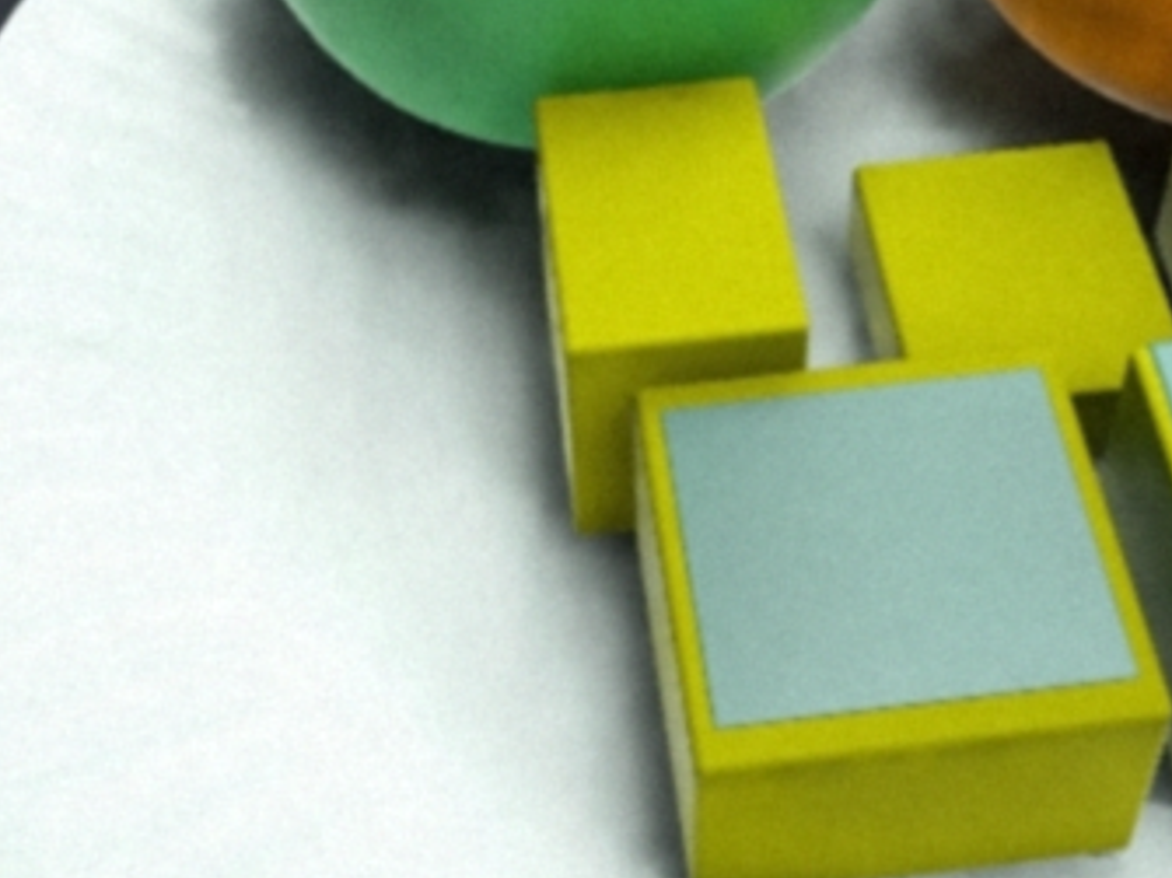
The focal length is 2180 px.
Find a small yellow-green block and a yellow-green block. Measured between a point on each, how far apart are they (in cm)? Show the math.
Small yellow-green block: at (638, 236), depth ≈ 19.9 cm
Yellow-green block: at (960, 582), depth ≈ 17.9 cm
Gap across the image ≈ 3.8 cm
Depth gap = 19.9 - 17.9 = 2.0 cm
Straight-line distance = √(gap across the image² + depth gap²) = √(3.8² + 2.0²) = 4.3 cm
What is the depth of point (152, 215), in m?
0.23
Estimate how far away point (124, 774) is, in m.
0.18
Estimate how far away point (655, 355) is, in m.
0.19
